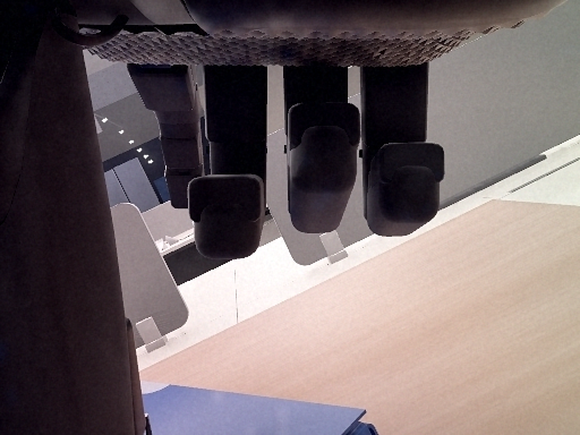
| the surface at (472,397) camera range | 21.9cm |
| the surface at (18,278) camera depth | 4.9cm |
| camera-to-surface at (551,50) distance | 119.0cm |
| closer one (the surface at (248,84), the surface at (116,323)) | the surface at (116,323) |
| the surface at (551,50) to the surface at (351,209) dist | 57.1cm |
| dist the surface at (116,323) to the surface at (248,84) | 7.9cm |
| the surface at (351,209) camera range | 116.5cm |
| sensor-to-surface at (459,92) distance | 117.4cm |
